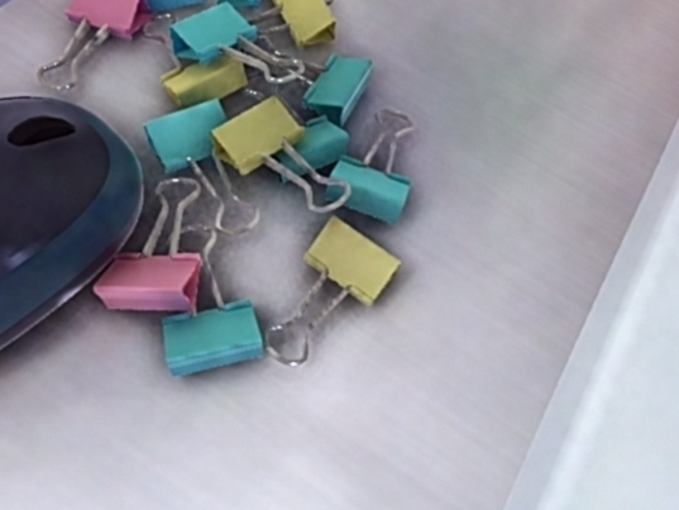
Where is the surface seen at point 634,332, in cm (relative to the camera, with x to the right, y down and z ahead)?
(5.6, 1.5, 9.6)

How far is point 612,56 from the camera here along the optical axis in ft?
0.740

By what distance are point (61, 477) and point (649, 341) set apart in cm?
13.9

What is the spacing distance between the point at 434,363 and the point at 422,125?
0.299 feet

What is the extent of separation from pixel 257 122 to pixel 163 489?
11.0cm

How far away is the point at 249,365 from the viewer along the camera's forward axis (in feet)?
0.464

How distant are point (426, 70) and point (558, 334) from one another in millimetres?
114

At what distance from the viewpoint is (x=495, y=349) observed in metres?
0.155

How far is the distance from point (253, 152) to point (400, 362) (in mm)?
79

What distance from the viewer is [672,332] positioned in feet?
0.318

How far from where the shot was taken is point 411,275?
0.534 feet

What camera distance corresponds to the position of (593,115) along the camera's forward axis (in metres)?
0.208

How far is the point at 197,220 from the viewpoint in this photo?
0.526ft

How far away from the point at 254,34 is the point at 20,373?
0.436ft

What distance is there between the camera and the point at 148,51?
0.622 feet

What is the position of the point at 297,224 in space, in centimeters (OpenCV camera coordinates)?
(-1.4, -0.9, 16.5)

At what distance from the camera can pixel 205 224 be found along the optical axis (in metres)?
0.160

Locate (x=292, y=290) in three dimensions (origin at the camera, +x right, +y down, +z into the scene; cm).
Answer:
(-1.5, 1.2, 15.4)
